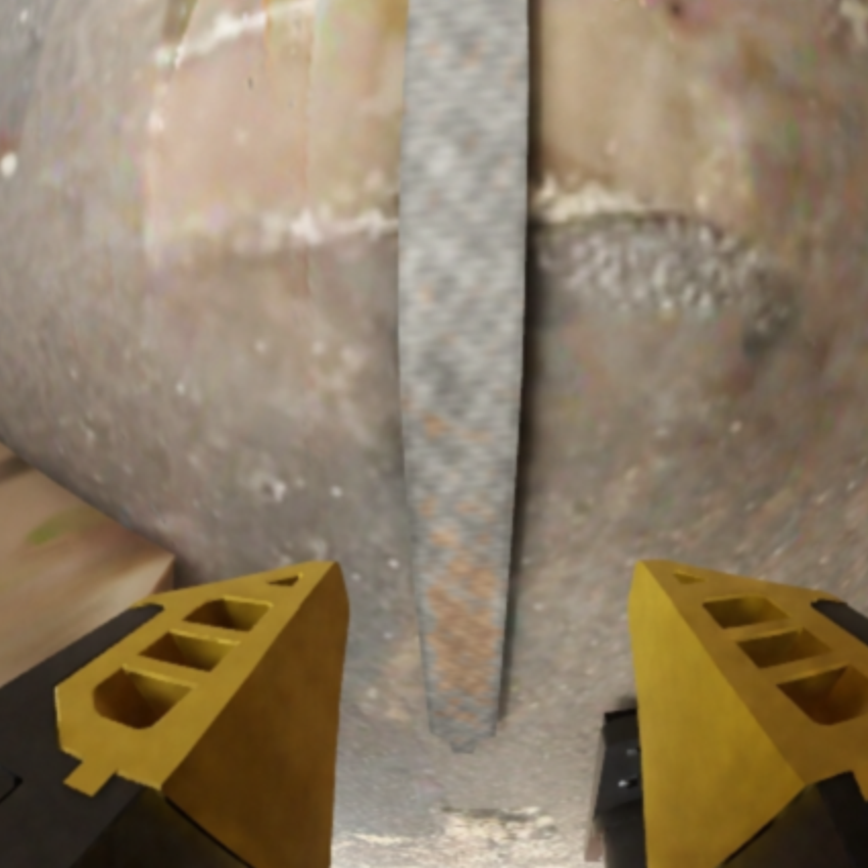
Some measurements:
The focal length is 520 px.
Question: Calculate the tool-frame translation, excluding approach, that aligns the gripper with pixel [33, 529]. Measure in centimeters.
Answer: left by 13.7 centimeters, down by 1.5 centimeters

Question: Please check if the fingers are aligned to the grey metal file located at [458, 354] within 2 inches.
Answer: yep

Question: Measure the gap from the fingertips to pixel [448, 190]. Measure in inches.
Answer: approximately 2.8 inches

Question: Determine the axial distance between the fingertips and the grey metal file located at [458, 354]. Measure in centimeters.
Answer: approximately 2.9 centimeters

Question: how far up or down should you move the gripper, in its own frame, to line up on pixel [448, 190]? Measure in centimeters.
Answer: up by 6.6 centimeters

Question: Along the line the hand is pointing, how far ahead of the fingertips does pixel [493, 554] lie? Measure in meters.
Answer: approximately 0.029 meters

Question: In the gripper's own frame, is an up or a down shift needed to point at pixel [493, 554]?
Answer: down

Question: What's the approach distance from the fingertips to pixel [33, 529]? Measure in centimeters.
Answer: approximately 1.3 centimeters

